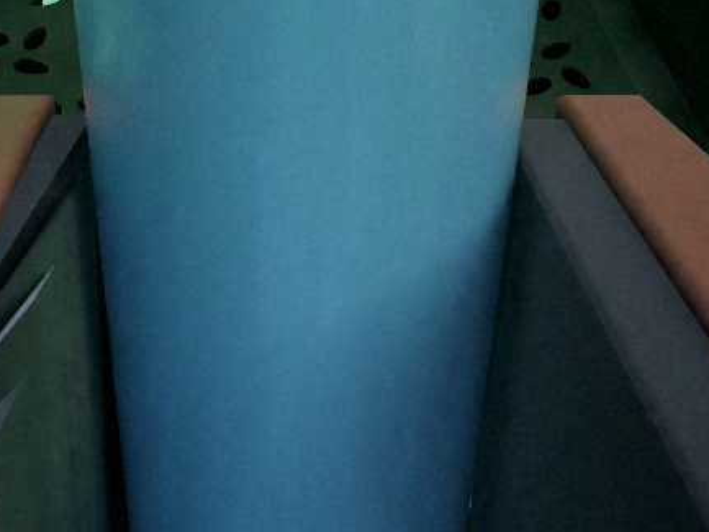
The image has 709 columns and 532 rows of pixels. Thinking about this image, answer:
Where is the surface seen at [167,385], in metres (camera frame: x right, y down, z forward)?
(-0.008, 0.005, 0.055)

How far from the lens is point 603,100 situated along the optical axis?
0.06 m

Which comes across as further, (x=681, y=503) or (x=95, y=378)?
(x=95, y=378)

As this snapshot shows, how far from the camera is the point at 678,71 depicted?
25.4 cm

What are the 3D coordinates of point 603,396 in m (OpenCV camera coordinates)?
(0.008, 0.004, 0.042)

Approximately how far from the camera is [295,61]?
0.145ft

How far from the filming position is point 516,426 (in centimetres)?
5.8

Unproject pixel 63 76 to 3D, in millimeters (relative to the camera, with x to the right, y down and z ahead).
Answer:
(-59, -38, 247)

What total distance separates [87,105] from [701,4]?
0.697 ft

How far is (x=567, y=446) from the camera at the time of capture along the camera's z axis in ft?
0.16

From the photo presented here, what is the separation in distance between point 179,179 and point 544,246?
0.050 ft

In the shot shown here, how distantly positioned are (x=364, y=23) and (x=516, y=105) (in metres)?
0.01

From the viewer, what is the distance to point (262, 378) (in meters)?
0.05

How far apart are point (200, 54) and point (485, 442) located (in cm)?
3.0

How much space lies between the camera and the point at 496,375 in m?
0.06

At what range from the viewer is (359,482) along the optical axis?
5.6cm

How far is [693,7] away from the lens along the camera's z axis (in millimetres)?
247

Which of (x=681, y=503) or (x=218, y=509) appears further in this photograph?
(x=218, y=509)
